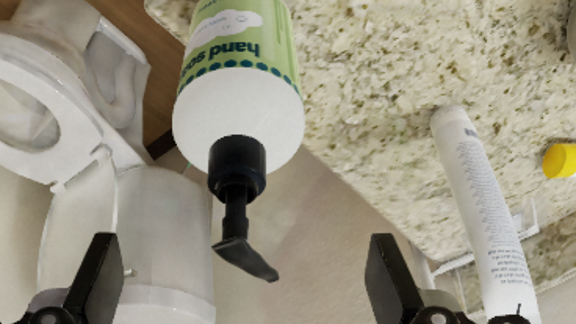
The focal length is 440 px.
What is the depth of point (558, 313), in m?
0.452
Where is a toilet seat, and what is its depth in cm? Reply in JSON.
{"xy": [74, 136], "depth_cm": 96.0}
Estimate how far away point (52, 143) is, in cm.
104.6
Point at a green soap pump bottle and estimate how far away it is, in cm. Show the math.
Pixel: (249, 33)
Edges: (180, 76), (298, 76)
Apparent size = 298 - 180 = 118 px
Real size ≈ 6.0 cm
Depth = focal length * real size / apparent size = 440 * 6.0 / 118 = 22.4 cm
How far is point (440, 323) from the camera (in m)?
0.096
